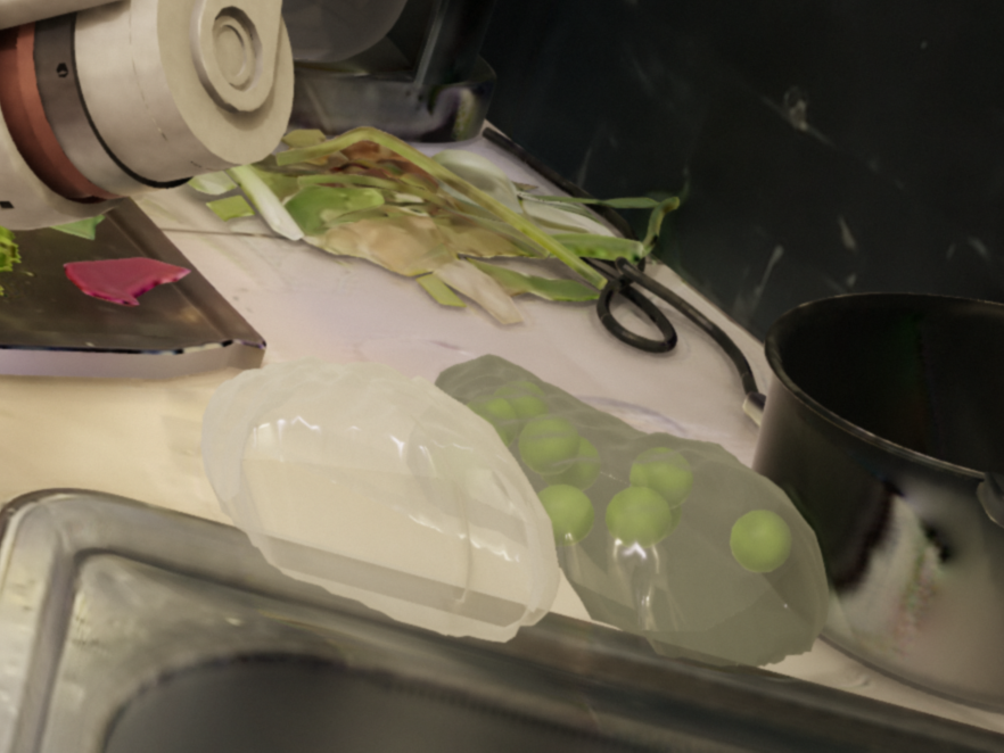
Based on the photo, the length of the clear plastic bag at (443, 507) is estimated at 0.15 metres.
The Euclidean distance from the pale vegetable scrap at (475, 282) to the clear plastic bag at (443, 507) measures 0.38 metres.
